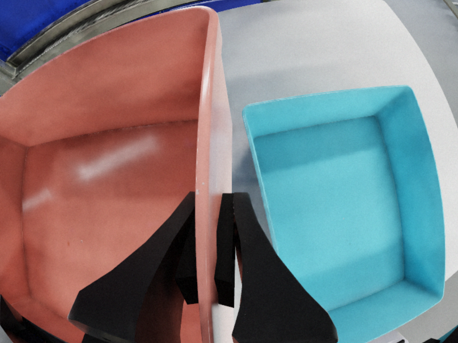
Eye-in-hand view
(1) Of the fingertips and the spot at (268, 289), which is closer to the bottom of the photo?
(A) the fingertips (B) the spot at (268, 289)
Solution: B
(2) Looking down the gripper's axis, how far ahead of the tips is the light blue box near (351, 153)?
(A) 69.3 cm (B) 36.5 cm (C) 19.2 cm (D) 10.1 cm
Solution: C
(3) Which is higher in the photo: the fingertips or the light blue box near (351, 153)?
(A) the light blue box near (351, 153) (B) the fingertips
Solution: A
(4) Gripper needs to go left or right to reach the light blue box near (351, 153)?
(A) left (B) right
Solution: B
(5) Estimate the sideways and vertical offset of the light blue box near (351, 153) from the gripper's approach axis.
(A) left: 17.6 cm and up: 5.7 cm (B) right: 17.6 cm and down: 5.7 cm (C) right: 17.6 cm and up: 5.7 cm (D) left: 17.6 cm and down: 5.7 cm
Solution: B
